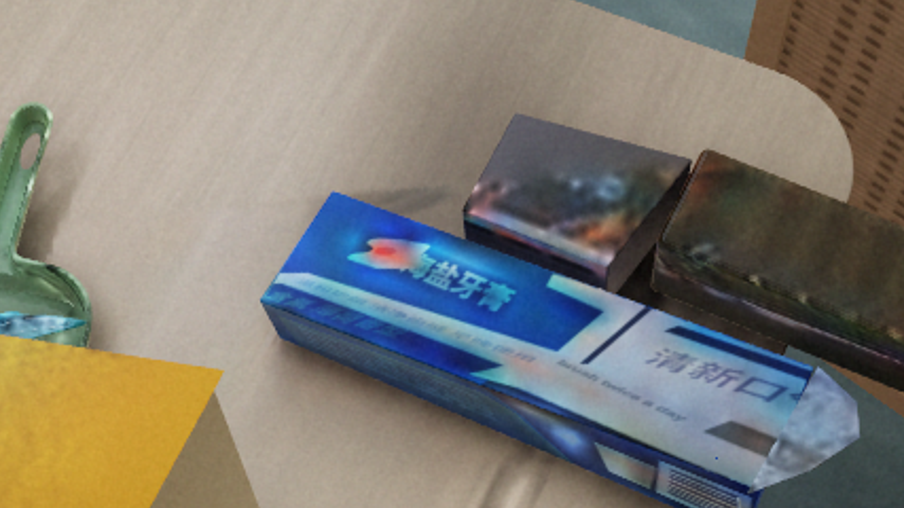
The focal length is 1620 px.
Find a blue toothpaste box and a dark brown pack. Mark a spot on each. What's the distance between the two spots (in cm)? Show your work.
Blue toothpaste box: pixel (396, 329), depth ≈ 69.4 cm
Dark brown pack: pixel (871, 295), depth ≈ 67.7 cm
Difference in the image plane ≈ 19.8 cm
Depth difference = 69.4 - 67.7 = 1.7 cm
Straight-line distance = √(difference in the image plane² + depth difference²) = √(19.8² + 1.7²) = 19.9 cm
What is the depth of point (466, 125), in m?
0.788
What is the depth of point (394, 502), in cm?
70.5
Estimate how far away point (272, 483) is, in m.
0.714
